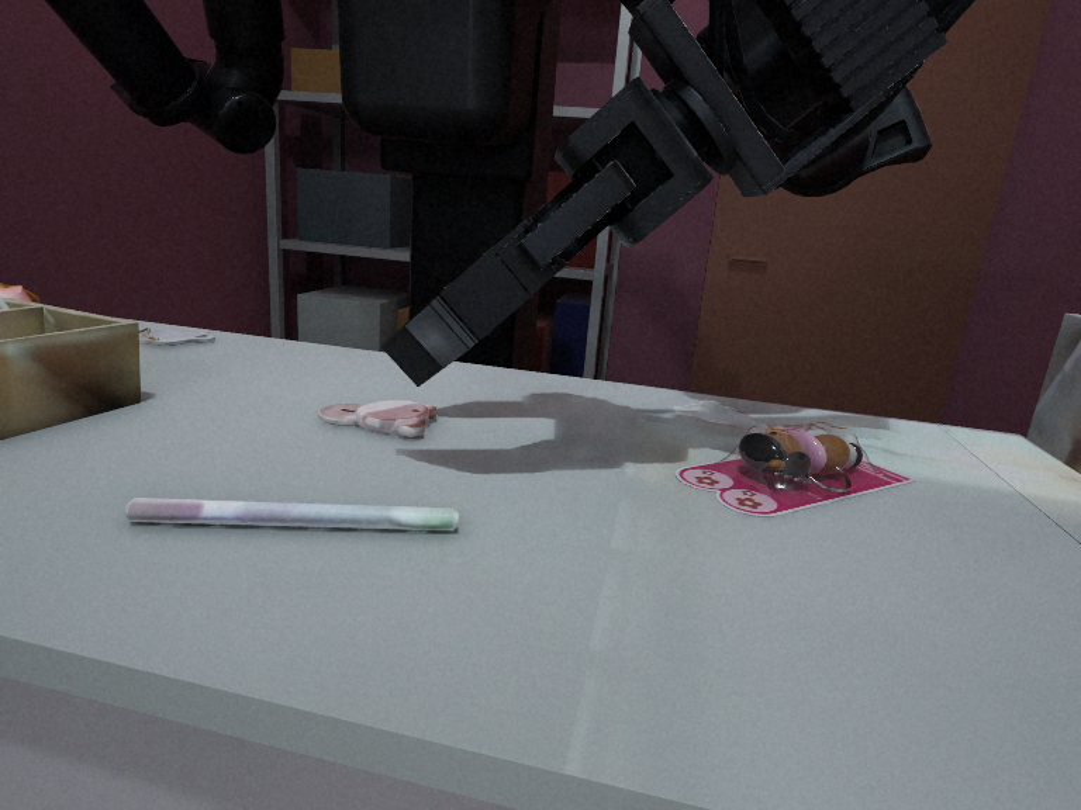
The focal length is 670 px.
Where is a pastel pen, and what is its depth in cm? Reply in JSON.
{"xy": [387, 519], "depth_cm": 26.3}
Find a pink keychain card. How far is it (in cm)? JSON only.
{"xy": [774, 476], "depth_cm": 33.0}
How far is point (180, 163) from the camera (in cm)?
171.9
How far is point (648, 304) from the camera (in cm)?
226.8
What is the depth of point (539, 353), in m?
2.024
